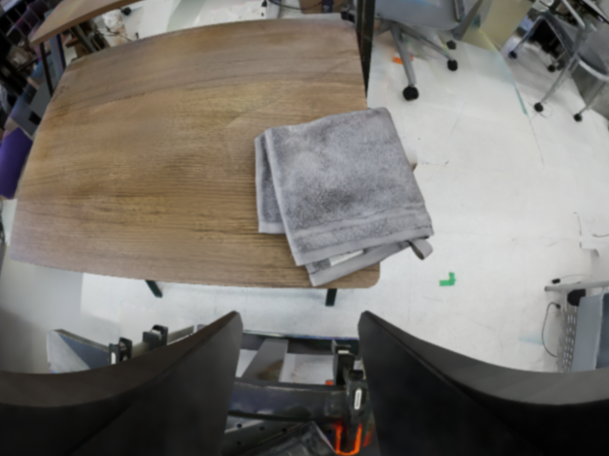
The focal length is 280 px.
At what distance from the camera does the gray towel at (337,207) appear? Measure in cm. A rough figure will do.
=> 30 cm
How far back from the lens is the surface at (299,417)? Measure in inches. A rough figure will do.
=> 10 in
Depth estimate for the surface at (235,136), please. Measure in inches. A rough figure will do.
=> 13 in
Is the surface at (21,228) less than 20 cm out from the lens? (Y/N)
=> N
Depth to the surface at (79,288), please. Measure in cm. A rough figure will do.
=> 97 cm
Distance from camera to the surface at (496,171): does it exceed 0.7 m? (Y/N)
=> Y
